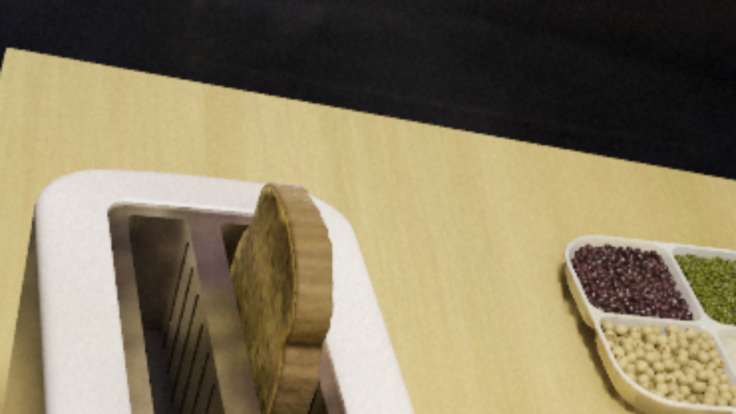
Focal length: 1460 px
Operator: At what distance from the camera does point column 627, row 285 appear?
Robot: 0.932 m
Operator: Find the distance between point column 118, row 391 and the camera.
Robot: 0.511 m
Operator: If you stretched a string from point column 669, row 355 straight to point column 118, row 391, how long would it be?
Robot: 0.452 m
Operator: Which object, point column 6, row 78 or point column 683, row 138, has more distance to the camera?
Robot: point column 683, row 138
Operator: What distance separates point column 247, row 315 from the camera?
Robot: 0.583 m
